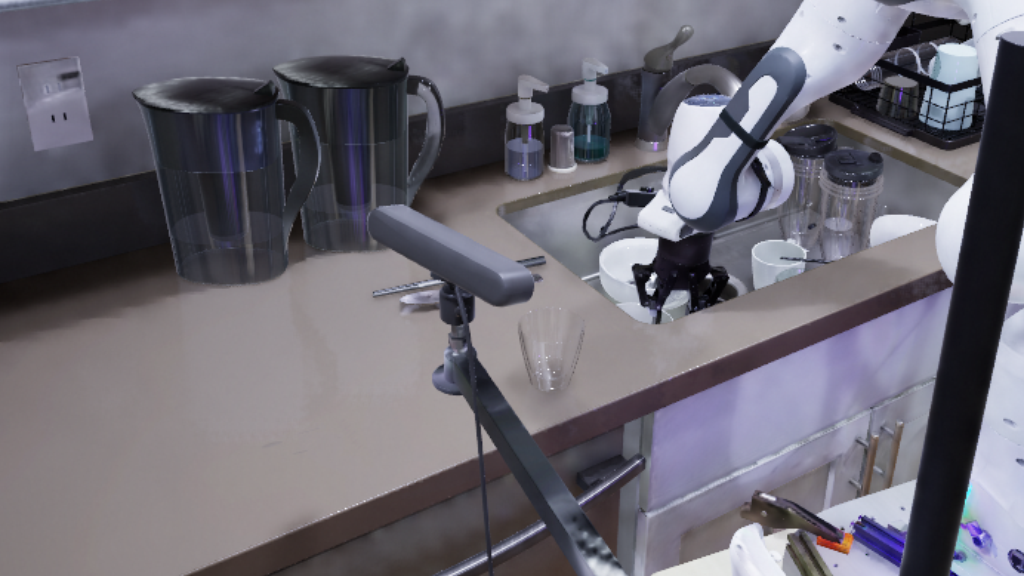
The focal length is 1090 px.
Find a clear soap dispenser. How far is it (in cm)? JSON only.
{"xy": [518, 154], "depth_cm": 170.6}
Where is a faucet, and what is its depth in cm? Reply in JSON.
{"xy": [656, 114], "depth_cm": 181.2}
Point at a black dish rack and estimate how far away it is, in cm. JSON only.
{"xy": [869, 111], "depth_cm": 203.4}
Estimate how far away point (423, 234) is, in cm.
88.3
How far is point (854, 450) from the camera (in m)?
1.586
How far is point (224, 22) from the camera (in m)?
1.469
